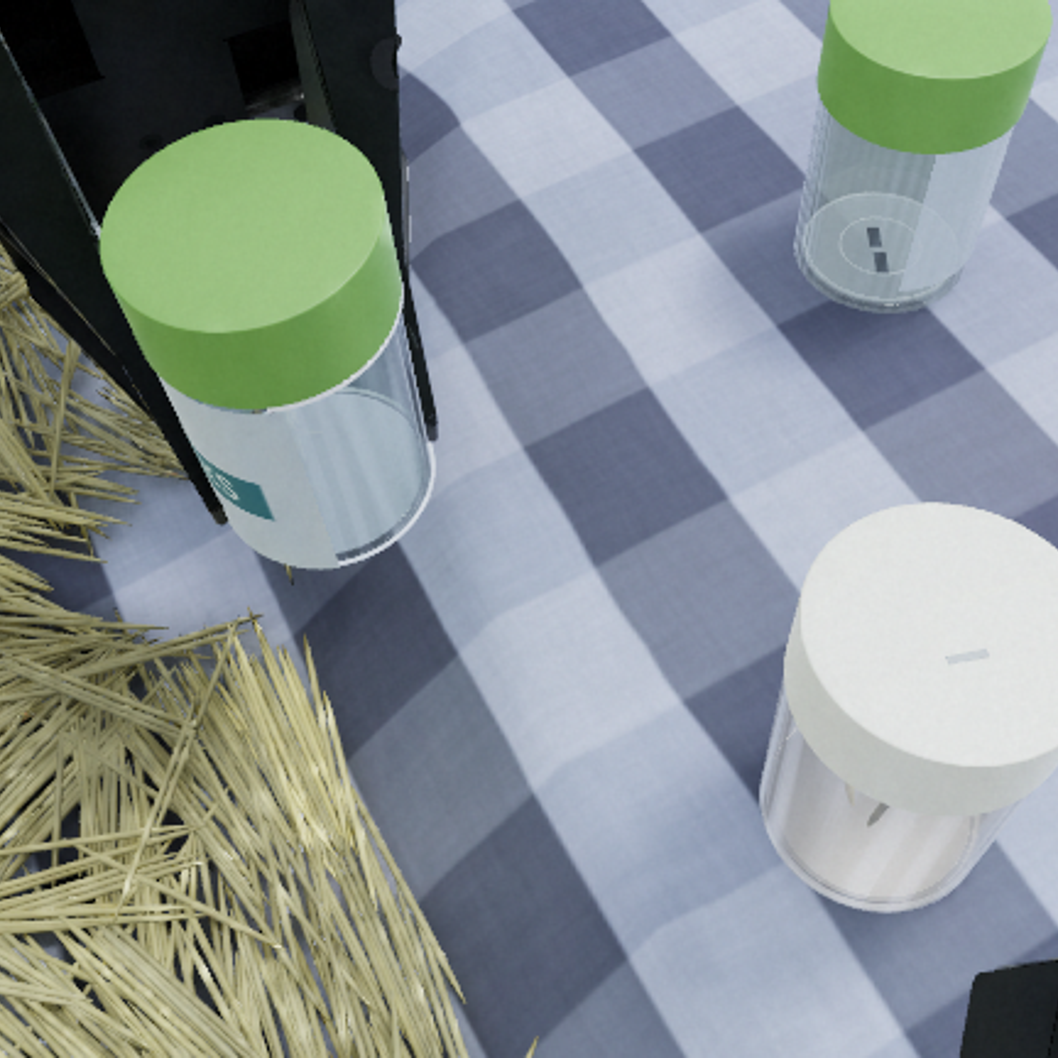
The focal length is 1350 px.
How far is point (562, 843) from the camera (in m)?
0.291
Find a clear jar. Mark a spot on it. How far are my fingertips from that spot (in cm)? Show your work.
Where the fingertips would meet: pixel (453, 951), depth ≈ 11.3 cm
Clear jar: pixel (902, 870), depth ≈ 25.1 cm
Forward = object depth - fingertip depth = 25.1 - 11.3 = 13.8 cm
Right of the fingertips ≈ 8.0 cm
Down from the fingertips ≈ 2.8 cm
Distance = √(forward² + right² + down²) = √(13.8² + 8.0² + 2.8²) = 16.2 cm
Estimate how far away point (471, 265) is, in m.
0.383
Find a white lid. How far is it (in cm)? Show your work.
Location: (1000, 652)
Edge pixels: (854, 785), (1026, 529)
Apparent size = √((1026 - 854)² + (785 - 529)²) = 308 px
Actual size ≈ 5.3 cm
Distance from the camera = focal length × actual size / apparent size = 1350 × 5.3 / 308 = 23.2 cm
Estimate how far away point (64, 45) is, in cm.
28.6
